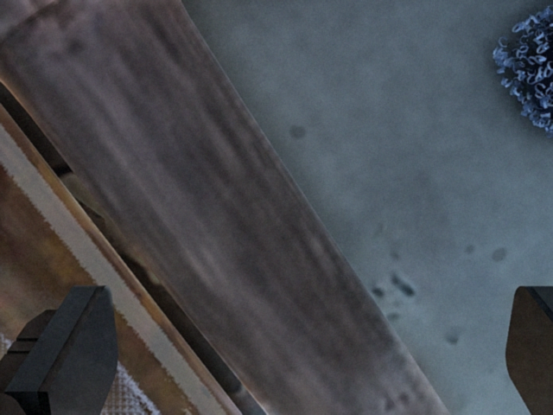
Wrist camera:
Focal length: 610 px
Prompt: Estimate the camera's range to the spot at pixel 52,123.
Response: Its depth is about 23 cm.

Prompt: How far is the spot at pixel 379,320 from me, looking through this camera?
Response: It's roughly 28 cm from the lens.

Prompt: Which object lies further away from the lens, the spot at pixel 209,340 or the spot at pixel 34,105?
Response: The spot at pixel 209,340, I'd say.

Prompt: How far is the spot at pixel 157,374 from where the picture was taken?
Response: 28 cm from the camera.

